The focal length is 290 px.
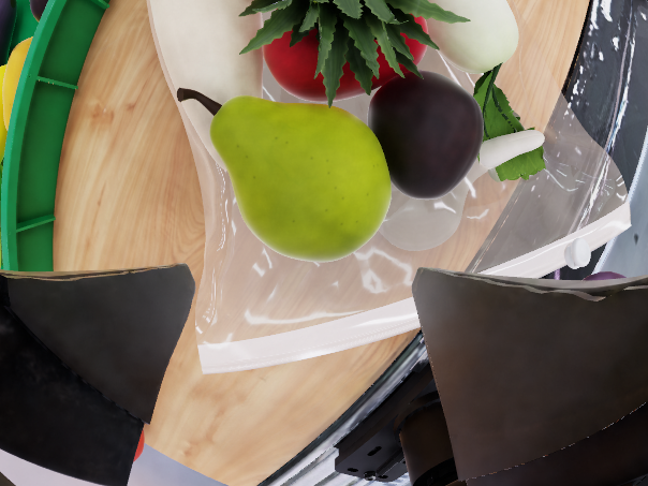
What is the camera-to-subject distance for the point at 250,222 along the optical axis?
0.114 m

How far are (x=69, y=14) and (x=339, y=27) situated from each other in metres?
0.204

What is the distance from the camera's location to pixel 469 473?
49 millimetres

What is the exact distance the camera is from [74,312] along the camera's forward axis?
42 mm

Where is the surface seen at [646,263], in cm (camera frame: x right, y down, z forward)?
(35.7, 3.4, 18.4)

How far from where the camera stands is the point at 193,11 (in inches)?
3.66

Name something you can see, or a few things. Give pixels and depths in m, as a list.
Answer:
- green pear (318, 164): 0.097 m

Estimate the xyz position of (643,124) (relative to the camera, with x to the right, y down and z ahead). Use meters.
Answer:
(0.310, -0.103, 0.144)

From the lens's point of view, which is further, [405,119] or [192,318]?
[192,318]

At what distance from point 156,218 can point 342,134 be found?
0.146 m

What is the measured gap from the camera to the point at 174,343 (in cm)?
8.4

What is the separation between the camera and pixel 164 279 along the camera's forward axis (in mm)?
79

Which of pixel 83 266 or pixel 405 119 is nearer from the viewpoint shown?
pixel 405 119

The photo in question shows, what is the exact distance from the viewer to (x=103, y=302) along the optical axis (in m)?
0.051

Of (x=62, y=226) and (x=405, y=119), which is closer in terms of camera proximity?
(x=405, y=119)

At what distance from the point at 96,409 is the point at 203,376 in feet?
0.609

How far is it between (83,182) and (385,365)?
27.1cm

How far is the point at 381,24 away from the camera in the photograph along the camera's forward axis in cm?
6.9
